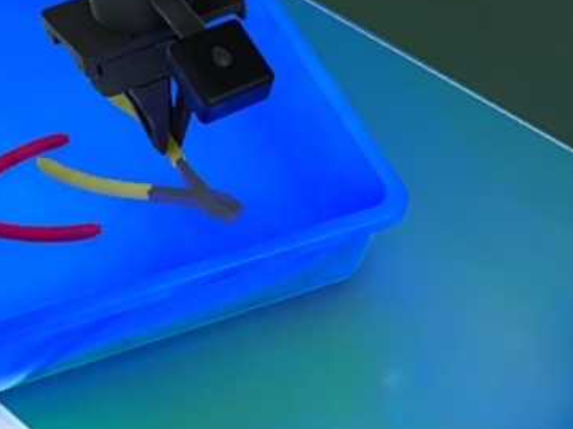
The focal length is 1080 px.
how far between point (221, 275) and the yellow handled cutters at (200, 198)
0.098 m
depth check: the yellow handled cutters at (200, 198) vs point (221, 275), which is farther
The yellow handled cutters at (200, 198)
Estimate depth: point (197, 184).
0.647 m
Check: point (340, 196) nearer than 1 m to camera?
Yes
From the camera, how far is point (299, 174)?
0.691 m
